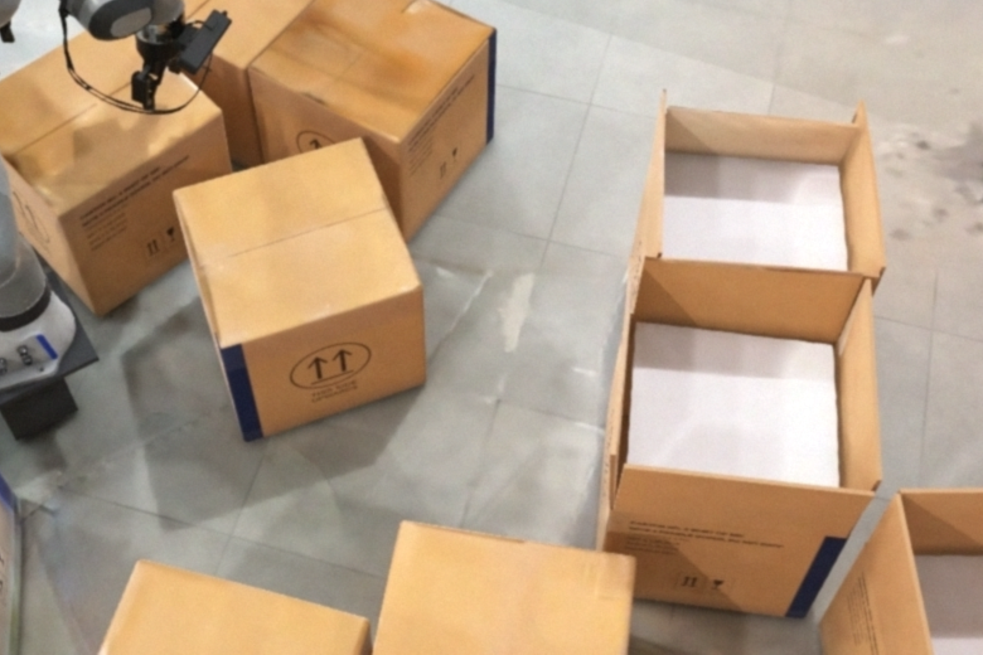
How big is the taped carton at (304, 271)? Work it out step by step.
Physical span ≈ 44.5 cm
Opposite edges: (272, 162), (346, 409)
Apparent span = √((346 - 272)² + (409 - 162)²) = 258 px
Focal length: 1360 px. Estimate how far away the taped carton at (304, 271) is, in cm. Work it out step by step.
Depth = focal length × physical span / apparent span = 1360 × 44.5 / 258 = 234.6 cm
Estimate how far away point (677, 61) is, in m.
2.91
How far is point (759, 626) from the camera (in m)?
2.15
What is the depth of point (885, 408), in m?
2.39
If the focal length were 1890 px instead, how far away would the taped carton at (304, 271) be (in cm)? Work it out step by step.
Depth = focal length × physical span / apparent span = 1890 × 44.5 / 258 = 326.0 cm
